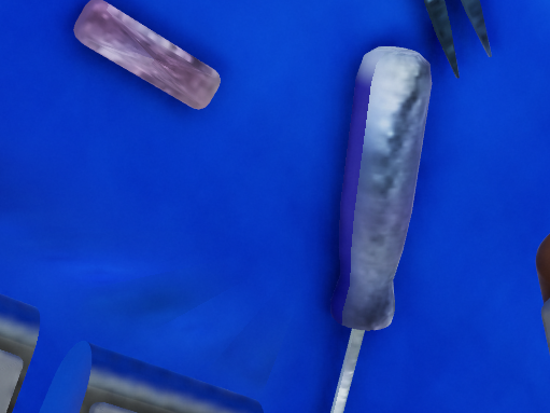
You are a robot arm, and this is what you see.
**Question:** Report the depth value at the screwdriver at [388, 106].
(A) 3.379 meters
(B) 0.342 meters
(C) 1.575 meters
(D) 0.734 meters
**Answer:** B

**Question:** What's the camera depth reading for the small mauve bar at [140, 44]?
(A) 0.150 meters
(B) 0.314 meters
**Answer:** B

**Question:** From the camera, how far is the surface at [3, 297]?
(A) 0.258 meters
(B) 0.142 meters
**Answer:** B

